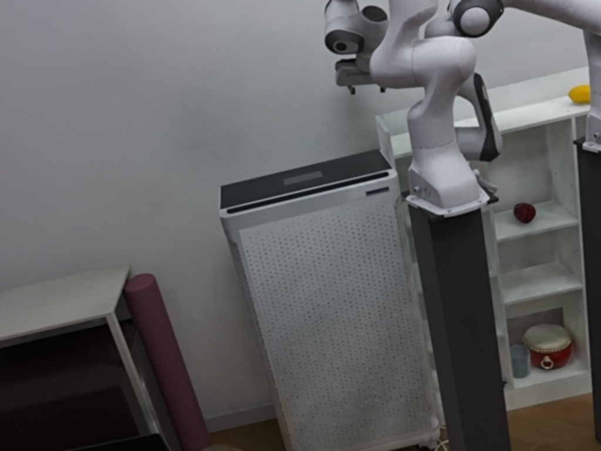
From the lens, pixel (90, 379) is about two hundred eighteen centimetres away.
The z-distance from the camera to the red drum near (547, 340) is two hundred fifty-one centimetres.
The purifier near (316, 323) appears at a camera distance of two hundred fifteen centimetres.
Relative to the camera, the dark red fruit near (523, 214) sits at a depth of two hundred twenty-seven centimetres.
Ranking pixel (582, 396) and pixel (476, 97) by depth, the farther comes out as pixel (582, 396).
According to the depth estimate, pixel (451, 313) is one hundred eighty-one centimetres from the camera.
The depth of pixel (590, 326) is two hundred ten centimetres.
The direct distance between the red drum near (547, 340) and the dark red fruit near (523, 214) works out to fifty-four centimetres.
